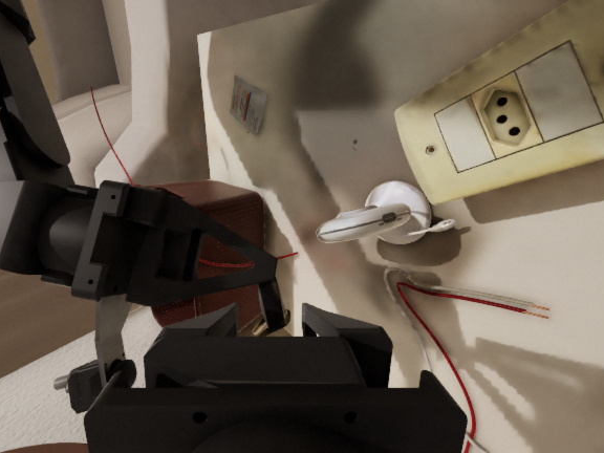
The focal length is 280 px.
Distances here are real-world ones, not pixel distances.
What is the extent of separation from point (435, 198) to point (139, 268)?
205mm

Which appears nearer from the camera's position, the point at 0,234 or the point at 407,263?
the point at 0,234

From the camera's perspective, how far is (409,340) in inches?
13.05

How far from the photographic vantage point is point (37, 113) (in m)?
0.184

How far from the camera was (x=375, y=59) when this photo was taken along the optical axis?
26.4cm

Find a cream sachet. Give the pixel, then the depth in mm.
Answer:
[245, 101], 394 mm

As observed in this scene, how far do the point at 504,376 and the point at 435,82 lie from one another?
263 millimetres

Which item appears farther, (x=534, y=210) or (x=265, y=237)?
(x=265, y=237)

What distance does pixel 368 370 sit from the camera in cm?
10.7

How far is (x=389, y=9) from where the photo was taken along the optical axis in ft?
0.803

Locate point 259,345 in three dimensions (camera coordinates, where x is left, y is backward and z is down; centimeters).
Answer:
(1.5, -9.4, 4.1)

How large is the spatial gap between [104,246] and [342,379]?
0.137 m

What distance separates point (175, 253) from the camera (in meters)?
0.161

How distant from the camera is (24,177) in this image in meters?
0.154

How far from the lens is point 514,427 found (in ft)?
0.921

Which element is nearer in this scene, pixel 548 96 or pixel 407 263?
pixel 548 96

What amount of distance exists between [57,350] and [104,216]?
542 mm

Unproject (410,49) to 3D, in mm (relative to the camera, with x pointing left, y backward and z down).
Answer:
(-87, -243, -147)
